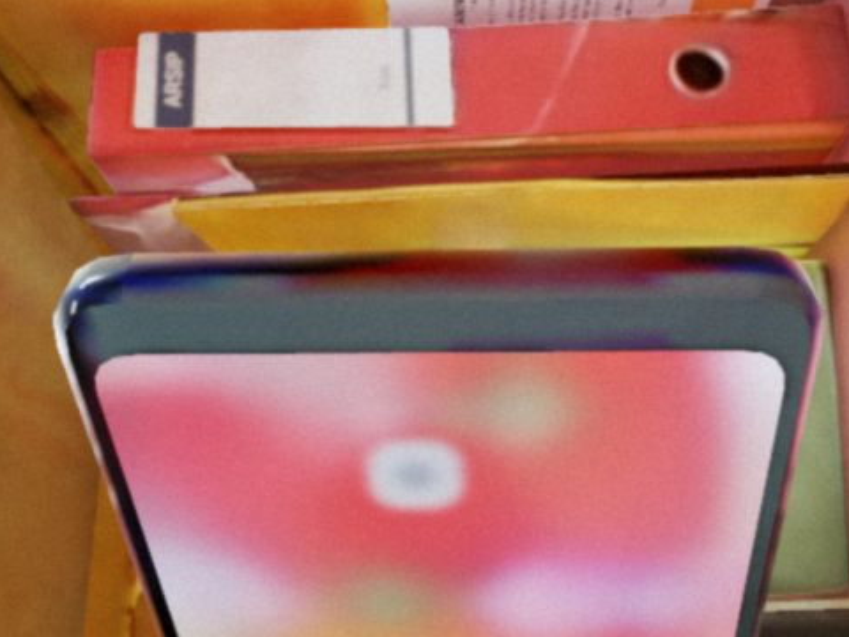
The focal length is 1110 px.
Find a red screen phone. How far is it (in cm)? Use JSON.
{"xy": [425, 572], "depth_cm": 12.7}
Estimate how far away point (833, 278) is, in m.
0.51
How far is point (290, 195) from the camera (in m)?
0.46
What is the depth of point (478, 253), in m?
0.11
